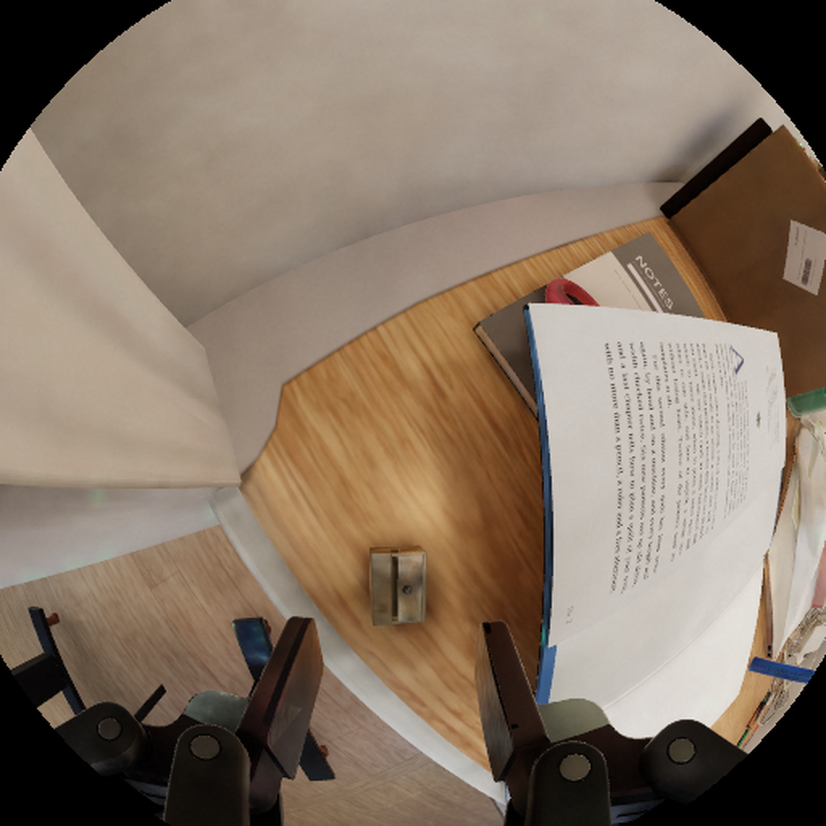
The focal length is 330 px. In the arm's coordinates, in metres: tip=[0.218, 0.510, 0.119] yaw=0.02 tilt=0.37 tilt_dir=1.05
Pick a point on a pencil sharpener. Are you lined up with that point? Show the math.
Pencil sharpener: at (400, 594)
Going straight down, the gripper lands at: (383, 599)
Gap right in the image ~ 0.006 m
Gap up in the image ~ 0.001 m
Image right, in the arm's axes = (cos(yaw), sin(yaw)) = (cos(0.02), sin(0.02)) = (1.000, 0.020)
Image up, in the arm's axes = (-sin(yaw), cos(yaw)) = (-0.020, 1.000)
Move = gap right * image right + gap up * image up = 0.006 * (1.000, 0.020) + 0.001 * (-0.020, 1.000) = (0.006, 0.001) m
New position = tip + move = (0.218, 0.510) + (0.006, 0.001) = (0.224, 0.511) m
Length of the move = sqrt(0.006**2 + 0.001**2) = 0.006 m
Lined up (within 0.02 m)? 0.006 < 0.02, so yes
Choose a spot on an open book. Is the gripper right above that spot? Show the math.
Open book: at (655, 542)
Going straight down, the gripper lands at: (383, 599)
Gap right in the image ~ 0.083 m
Gap up in the image ~ 0.018 m
Image right, in the arm's axes = (cos(yaw), sin(yaw)) = (cos(0.02), sin(0.02)) = (1.000, 0.020)
Image up, in the arm's axes = (-sin(yaw), cos(yaw)) = (-0.020, 1.000)
Move = gap right * image right + gap up * image up = 0.083 * (1.000, 0.020) + 0.018 * (-0.020, 1.000) = (0.083, 0.020) m
New position = tip + move = (0.218, 0.510) + (0.083, 0.020) = (0.301, 0.530) m
Length of the move = sqrt(0.083**2 + 0.020**2) = 0.085 m
Lined up (within 0.02 m)? 0.085 >= 0.02, so no
